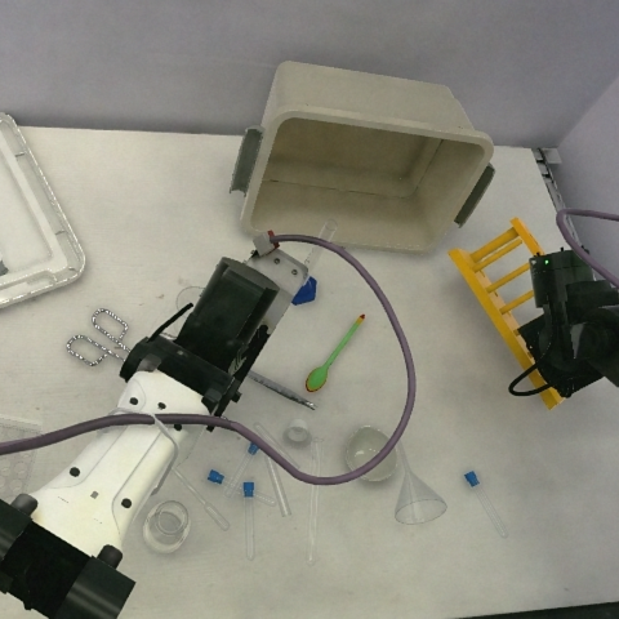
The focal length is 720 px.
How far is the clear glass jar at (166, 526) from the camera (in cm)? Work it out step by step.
Physical size ≈ 4.5 cm
Opposite edges: (150, 510), (181, 541)
Size in the image = √((181 − 150)² + (541 − 510)²) = 44 px
Distance from the camera = focal length × physical size ÷ size in the image = 720 × 4.5 ÷ 44 = 73.6 cm
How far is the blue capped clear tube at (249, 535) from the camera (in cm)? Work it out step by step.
Physical size ≈ 7.6 cm
Opposite edges: (249, 490), (249, 560)
Size in the image = 560 − 490 = 70 px
Distance from the camera = focal length × physical size ÷ size in the image = 720 × 7.6 ÷ 70 = 78.2 cm
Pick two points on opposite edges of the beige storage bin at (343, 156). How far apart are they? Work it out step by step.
Physical size ≈ 34.2 cm
Opposite edges: (241, 143), (491, 181)
Size in the image = √((491 − 241)² + (181 − 143)²) = 253 px
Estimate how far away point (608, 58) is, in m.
1.060
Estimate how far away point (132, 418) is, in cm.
45.3
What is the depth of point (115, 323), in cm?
91.8
